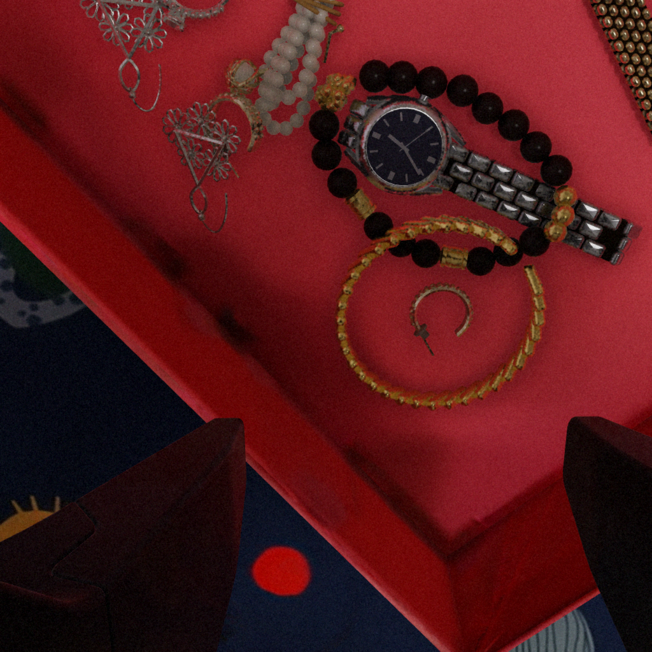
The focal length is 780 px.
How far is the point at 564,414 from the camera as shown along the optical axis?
0.23 metres

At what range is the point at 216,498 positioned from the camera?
8.8cm

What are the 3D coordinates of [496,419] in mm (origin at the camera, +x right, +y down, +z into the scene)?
(52, 29, 236)

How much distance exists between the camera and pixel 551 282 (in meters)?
0.22

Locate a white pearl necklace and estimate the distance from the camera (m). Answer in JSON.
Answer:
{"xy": [269, 92], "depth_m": 0.196}

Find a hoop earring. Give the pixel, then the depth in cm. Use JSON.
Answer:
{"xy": [457, 291], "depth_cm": 21.8}

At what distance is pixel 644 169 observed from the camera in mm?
209

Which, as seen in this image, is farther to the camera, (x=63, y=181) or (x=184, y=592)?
(x=63, y=181)

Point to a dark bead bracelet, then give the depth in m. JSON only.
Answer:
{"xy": [481, 105], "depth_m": 0.197}

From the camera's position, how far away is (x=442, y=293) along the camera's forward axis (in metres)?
0.22

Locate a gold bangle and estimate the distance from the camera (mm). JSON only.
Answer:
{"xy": [484, 231], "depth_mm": 201}

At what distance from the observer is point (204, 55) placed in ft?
0.67

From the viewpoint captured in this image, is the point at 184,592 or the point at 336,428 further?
the point at 336,428

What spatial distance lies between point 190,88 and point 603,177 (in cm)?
11.4

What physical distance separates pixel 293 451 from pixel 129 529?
0.14 m

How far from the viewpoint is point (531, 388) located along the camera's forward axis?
0.761ft

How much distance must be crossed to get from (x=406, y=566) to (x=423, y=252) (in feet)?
0.29

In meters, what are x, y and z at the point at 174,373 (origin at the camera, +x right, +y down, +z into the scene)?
(-0.036, 0.011, 0.183)

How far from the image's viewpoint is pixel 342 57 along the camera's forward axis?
202 millimetres

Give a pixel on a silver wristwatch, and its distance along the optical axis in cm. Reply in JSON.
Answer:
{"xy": [401, 127], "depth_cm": 19.9}

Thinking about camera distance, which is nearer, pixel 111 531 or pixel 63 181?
pixel 111 531

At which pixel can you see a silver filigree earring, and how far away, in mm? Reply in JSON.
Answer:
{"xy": [148, 28], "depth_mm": 199}

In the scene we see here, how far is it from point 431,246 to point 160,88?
0.274ft
